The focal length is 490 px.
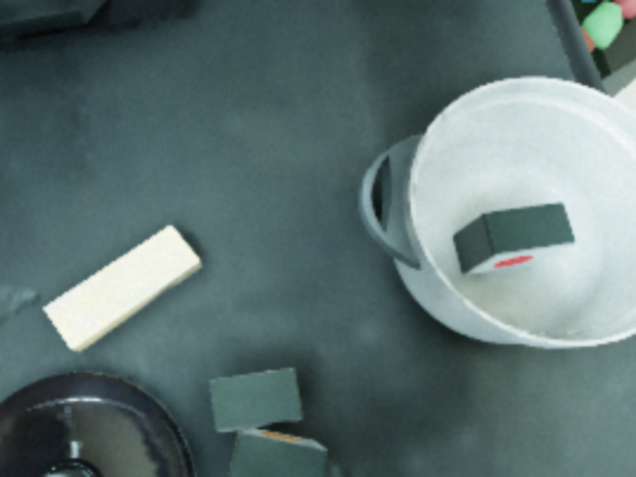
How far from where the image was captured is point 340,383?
9.46 inches

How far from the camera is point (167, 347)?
9.20 inches

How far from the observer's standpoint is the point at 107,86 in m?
0.273

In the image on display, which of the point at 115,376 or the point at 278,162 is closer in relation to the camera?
the point at 115,376

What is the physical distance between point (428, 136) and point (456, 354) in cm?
10.9

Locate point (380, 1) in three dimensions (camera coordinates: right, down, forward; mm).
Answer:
(35, -143, 312)

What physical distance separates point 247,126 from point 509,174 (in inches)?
5.67

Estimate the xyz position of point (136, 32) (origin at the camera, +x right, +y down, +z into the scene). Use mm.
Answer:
(-110, -123, 286)

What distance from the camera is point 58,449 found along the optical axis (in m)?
0.200

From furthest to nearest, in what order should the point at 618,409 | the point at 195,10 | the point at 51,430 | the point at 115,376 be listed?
the point at 195,10, the point at 618,409, the point at 115,376, the point at 51,430

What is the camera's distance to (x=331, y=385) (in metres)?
0.239

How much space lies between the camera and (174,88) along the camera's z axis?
0.910 ft

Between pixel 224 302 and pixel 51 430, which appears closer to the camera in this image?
pixel 51 430

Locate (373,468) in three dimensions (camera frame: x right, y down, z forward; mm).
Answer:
(25, 109, 230)

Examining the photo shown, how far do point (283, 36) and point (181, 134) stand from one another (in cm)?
8.6

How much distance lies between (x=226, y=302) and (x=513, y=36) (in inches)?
9.09

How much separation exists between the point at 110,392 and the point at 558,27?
32.6 cm

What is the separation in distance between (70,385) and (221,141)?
15.0 cm

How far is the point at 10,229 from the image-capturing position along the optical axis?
0.790 feet

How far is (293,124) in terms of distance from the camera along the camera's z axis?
0.918 feet

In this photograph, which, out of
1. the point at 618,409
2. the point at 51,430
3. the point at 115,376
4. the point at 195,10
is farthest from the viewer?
the point at 195,10

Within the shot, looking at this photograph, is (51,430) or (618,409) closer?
(51,430)

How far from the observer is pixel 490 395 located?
9.78 inches
